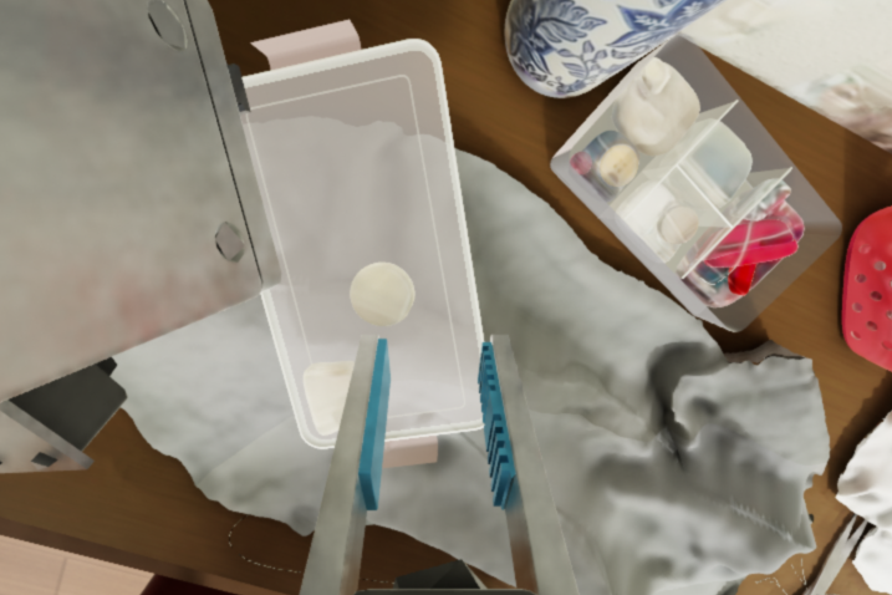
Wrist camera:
the grey divided organizer box seen at (710, 227) offset from the fingertips along pointing direction ... 13 cm
the point at (497, 192) lateral offset from the gripper axis ... Right: 4 cm
the point at (194, 438) side relative to gripper (left/right) ... Left
the coral-red perforated basket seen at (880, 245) horizontal side vs hand ... Right
the point at (251, 372) distance (gripper tips) ... 16 cm
TCP lateral offset to the grey divided organizer box seen at (710, 227) ... Right: 18 cm
